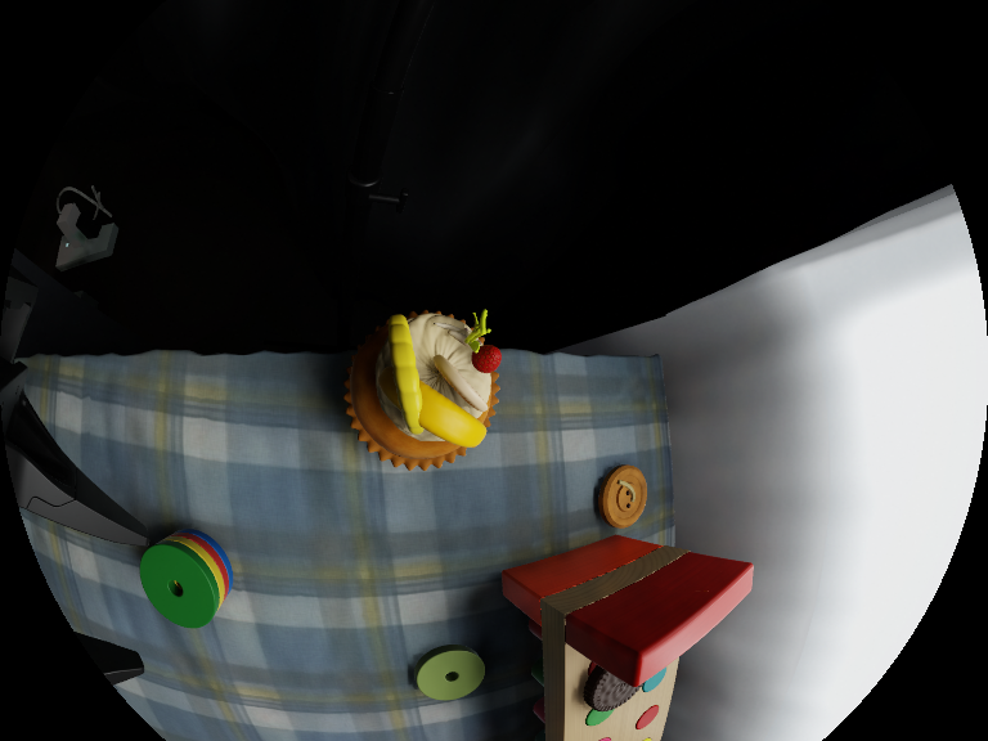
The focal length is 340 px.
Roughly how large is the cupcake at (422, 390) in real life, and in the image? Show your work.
Real size ≈ 6.6 cm
Endpoints: (421, 312), (424, 470)
Size in the image = √((424 − 421)² + (470 − 312)²) = 158 px
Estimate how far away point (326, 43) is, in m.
0.201
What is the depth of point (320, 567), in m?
0.139
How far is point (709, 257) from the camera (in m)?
0.343
